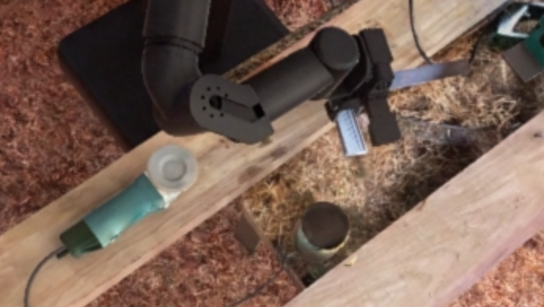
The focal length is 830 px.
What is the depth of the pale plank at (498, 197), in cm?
159.0
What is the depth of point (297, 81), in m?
1.235
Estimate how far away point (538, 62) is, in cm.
180.4
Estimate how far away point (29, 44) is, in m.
2.408
